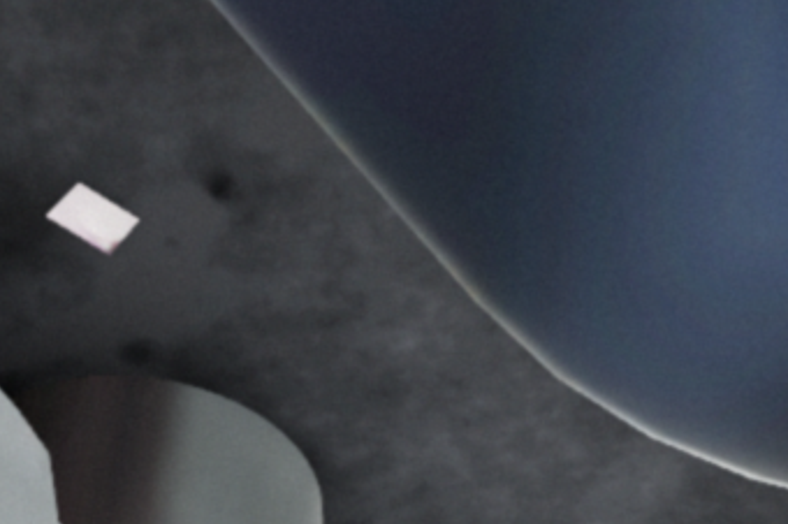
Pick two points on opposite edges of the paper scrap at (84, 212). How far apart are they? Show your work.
Physical span ~ 4.5 cm
Edges: (62, 199), (125, 237)
Span in pixels = sqrt((125 - 62)**2 + (237 - 199)**2) = 74 px
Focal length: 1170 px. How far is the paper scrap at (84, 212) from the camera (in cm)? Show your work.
Depth = focal length * physical span / span in pixels = 1170 * 4.5 / 74 = 71.1 cm
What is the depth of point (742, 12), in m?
0.193
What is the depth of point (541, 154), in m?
0.209
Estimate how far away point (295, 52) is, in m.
0.201
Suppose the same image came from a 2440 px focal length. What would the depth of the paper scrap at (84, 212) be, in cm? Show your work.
Depth = focal length * physical span / span in pixels = 2440 * 4.5 / 74 = 148.4 cm
